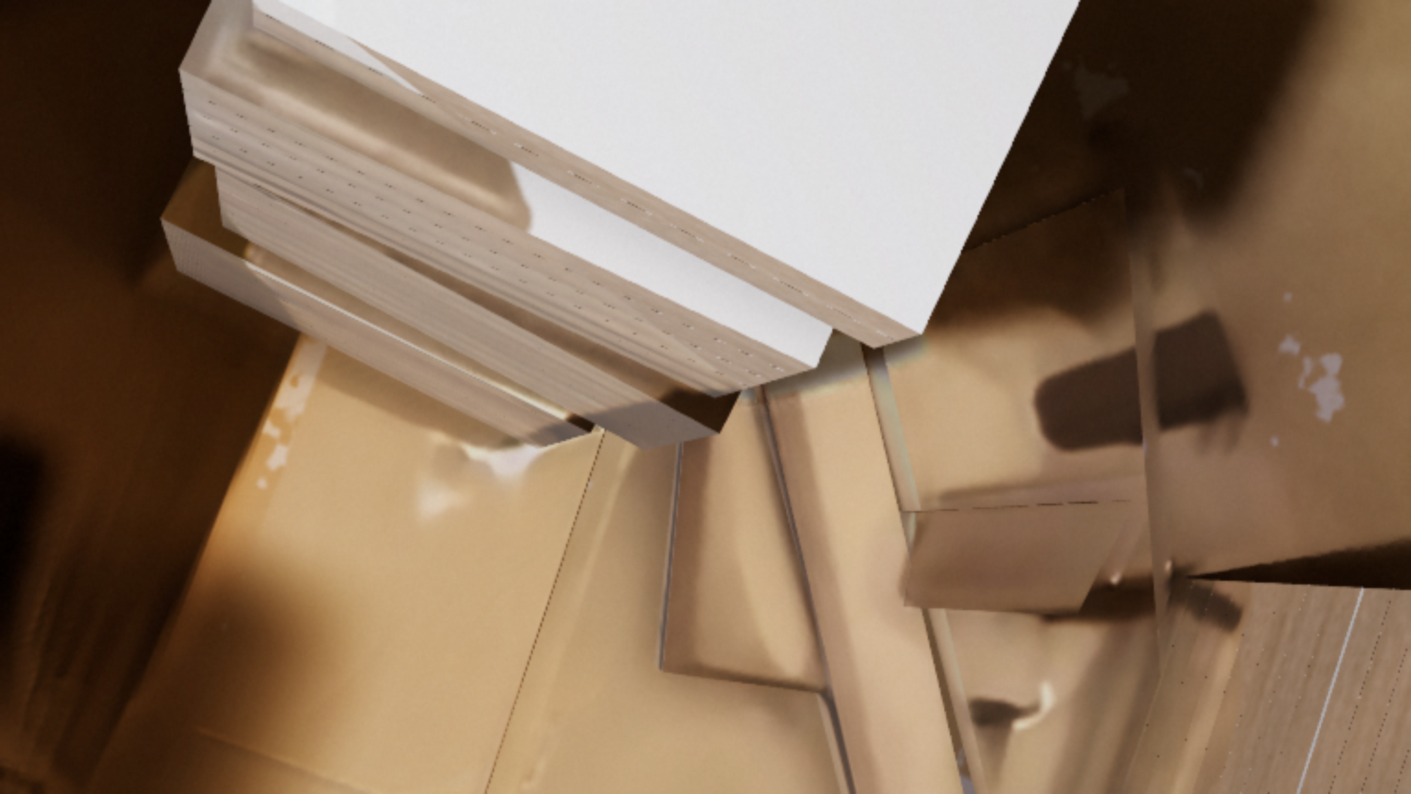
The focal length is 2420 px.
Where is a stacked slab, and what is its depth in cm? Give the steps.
Position in the image: (302, 100)
Edges: (195, 34), (830, 335)
Apparent size = √((830 - 195)² + (335 - 34)²) = 703 px
True size ≈ 12.0 cm
Distance from the camera = focal length × true size / apparent size = 2420 × 12.0 / 703 = 41.3 cm
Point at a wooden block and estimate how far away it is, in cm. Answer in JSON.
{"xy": [419, 304], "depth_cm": 55.9}
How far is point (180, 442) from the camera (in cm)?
71.9
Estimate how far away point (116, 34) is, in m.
0.722
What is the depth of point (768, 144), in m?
0.392
